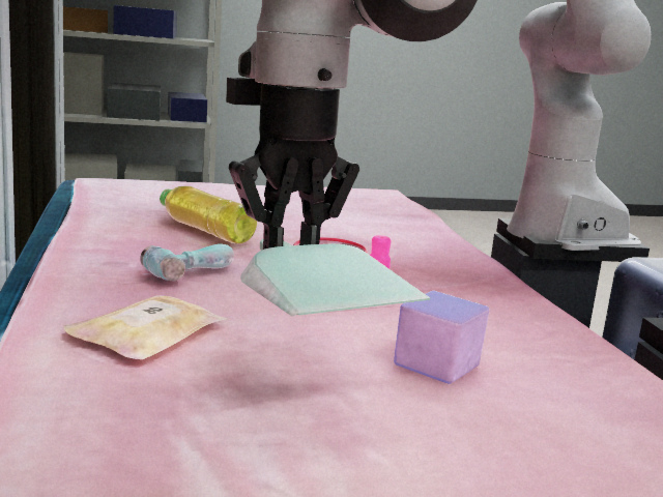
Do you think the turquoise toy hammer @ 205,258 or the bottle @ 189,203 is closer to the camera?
turquoise toy hammer

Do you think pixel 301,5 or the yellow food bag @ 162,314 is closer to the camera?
pixel 301,5

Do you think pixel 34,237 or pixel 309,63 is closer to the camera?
pixel 309,63

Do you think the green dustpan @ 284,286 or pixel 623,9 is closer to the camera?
green dustpan @ 284,286

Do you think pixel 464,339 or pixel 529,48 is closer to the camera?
pixel 464,339

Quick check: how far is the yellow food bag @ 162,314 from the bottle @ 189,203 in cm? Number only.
43.1

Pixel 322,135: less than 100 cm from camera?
Yes.

